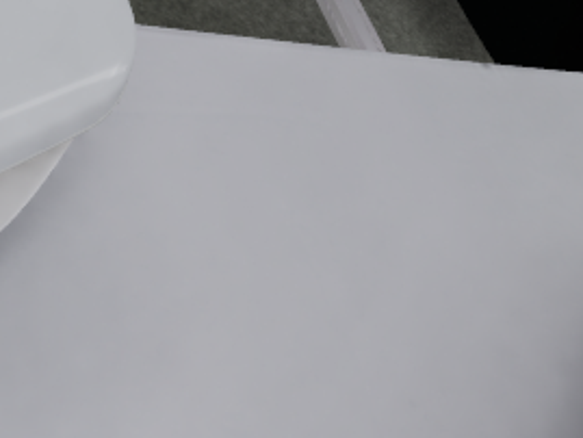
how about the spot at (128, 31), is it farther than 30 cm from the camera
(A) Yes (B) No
(B) No
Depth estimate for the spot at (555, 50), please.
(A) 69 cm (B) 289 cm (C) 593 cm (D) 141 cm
(D) 141 cm
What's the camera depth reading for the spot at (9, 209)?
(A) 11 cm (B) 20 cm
(B) 20 cm
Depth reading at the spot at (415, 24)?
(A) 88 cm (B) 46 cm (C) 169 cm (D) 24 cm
(C) 169 cm
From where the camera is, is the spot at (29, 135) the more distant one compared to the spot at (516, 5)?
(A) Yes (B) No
(B) No
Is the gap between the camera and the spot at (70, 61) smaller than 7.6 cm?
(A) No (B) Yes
(A) No
